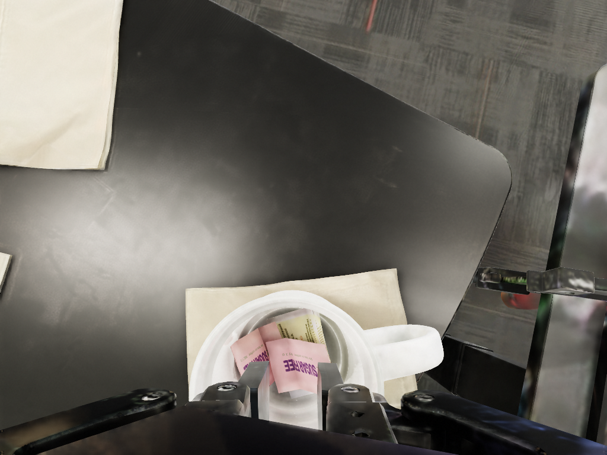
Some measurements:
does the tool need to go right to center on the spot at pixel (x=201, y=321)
no
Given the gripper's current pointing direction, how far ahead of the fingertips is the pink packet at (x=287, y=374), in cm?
Close to 11.1 cm.
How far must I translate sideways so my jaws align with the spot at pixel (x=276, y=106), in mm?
18 mm left to line up with the spot at pixel (x=276, y=106).
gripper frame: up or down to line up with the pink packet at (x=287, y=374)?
To aim directly at the pink packet at (x=287, y=374), the end effector must shift, in its own frame, down.
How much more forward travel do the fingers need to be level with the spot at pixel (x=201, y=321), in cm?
14.3 cm along the approach axis.
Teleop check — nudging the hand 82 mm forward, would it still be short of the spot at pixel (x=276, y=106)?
yes
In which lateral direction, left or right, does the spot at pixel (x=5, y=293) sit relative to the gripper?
Pretty sure it's left.
